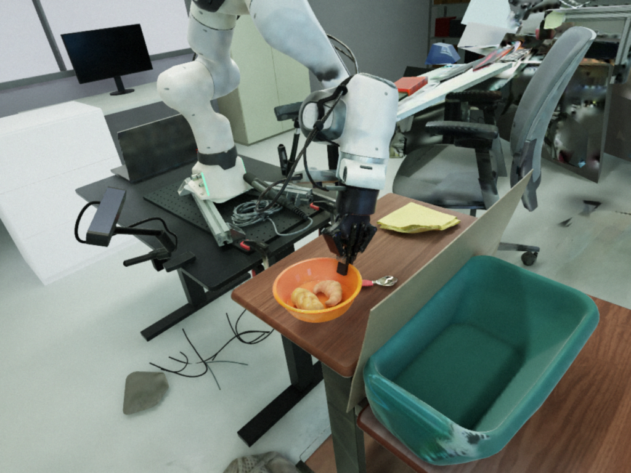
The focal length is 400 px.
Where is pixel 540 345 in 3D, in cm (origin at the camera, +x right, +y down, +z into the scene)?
(43.4, 21.0, 78.2)

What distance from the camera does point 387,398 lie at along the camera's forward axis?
63.6 cm

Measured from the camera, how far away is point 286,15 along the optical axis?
73.7 centimetres

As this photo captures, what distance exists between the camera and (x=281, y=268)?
0.950 metres

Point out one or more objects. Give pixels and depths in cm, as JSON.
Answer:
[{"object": "laptop", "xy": [159, 142], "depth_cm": 157.8}, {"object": "grey chair", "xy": [431, 167], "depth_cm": 190.9}, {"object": "yellow towel", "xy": [410, 213], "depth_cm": 108.2}, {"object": "teal tub", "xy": [466, 366], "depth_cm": 79.9}, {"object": "brown cardboard sheet", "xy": [419, 283], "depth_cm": 66.1}]

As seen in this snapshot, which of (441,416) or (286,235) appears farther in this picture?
(286,235)

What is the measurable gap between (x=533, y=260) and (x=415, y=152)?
0.807 meters

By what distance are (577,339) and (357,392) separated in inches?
14.85

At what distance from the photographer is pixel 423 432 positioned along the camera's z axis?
0.614 metres

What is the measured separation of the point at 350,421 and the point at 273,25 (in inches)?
31.16

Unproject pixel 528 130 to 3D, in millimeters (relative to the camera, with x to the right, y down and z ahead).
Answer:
(773, -386, 1469)

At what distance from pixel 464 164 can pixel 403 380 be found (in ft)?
4.452

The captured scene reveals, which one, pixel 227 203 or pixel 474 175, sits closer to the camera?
pixel 227 203

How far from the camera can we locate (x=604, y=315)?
2.903 ft

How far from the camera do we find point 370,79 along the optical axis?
25.58 inches

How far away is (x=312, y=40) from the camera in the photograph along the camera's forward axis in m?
0.781

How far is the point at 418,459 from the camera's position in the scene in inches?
26.04

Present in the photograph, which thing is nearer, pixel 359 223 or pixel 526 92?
pixel 359 223
